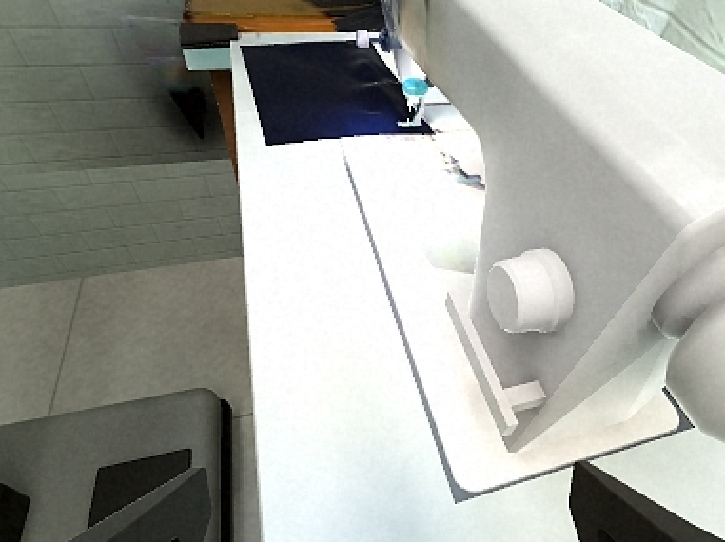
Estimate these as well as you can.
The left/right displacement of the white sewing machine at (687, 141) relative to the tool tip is 106 mm to the right.
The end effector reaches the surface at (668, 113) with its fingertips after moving 106 mm to the right, 92 mm up and 85 mm forward.
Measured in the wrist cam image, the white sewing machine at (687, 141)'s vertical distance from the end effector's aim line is 81 mm up.
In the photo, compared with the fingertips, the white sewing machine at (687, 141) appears higher.
